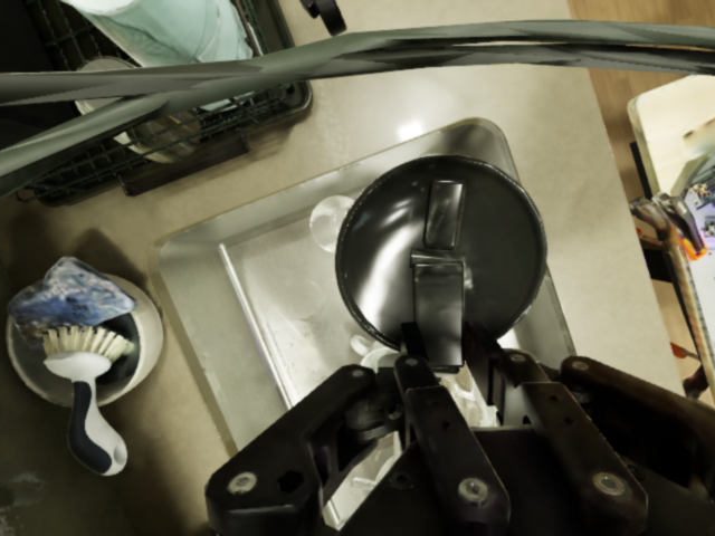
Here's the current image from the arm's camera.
The dish brush @ (85, 440) and the blue scrubber @ (56, 304) sit about 126 millimetres from each other.
The direct distance between the surface at (183, 476) and the surface at (41, 488) works out to 119 millimetres.
The camera sees the surface at (41, 488) at a depth of 360 millimetres.
The camera is separated from the dish brush @ (85, 440) by 341 millimetres.
